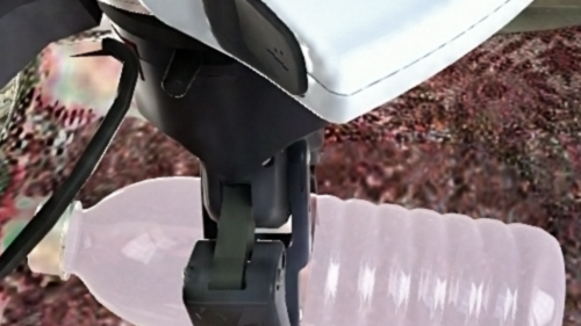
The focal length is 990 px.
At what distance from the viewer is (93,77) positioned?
0.497 metres

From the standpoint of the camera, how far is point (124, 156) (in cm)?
47.9

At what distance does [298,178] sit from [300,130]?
0.036m

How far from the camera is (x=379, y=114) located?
0.493m

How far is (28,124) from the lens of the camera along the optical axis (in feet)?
1.627

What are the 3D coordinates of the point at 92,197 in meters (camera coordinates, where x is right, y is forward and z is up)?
(-0.093, 0.465, -0.016)

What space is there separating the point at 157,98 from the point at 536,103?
272 millimetres

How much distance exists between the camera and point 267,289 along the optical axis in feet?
0.900

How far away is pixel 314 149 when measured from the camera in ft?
1.198

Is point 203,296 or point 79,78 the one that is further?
point 79,78

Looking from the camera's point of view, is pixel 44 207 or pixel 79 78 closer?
pixel 44 207

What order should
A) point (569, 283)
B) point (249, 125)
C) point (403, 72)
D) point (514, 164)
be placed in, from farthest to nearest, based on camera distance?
point (514, 164) → point (569, 283) → point (249, 125) → point (403, 72)

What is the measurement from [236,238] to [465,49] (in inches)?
4.04

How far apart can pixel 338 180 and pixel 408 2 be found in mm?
275

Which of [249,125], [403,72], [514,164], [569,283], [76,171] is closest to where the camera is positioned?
[403,72]

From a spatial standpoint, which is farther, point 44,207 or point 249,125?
point 249,125

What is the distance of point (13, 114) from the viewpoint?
0.503 m

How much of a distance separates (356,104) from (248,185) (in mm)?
99

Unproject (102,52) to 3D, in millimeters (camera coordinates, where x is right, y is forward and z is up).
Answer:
(-48, 252, 28)

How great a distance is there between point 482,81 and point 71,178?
0.312m

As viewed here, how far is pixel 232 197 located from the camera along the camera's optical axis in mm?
294

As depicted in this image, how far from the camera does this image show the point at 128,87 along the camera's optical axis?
0.795 ft

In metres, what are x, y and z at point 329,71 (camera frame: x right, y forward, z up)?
(0.008, 0.194, 0.018)
